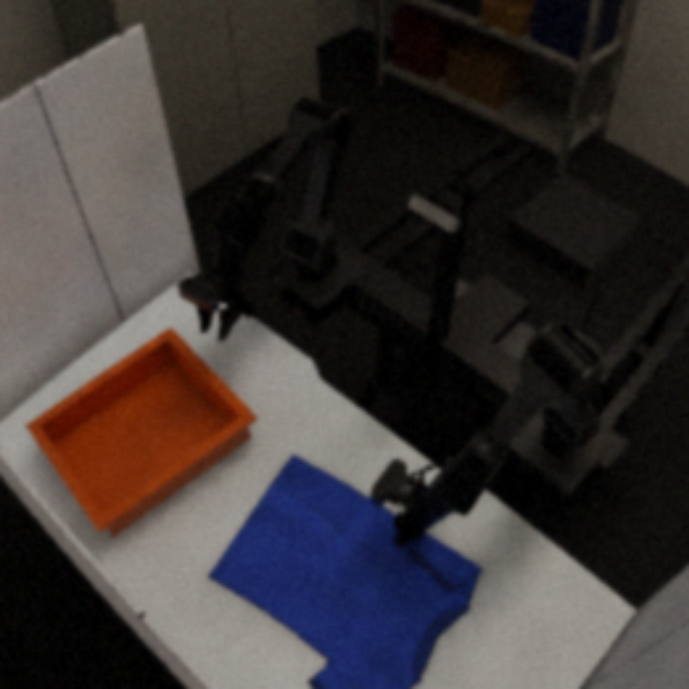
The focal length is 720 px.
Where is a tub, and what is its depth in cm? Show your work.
Location: (106, 463)
Endpoints: (66, 484), (217, 375)
Span in pixels = √((217 - 66)² + (484 - 375)²) = 186 px
Physical span ≈ 35.0 cm
Depth = focal length · physical span / span in pixels = 720 · 35.0 / 186 = 135.5 cm
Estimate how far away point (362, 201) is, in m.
2.729
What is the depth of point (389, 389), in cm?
200.9
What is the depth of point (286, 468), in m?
1.341
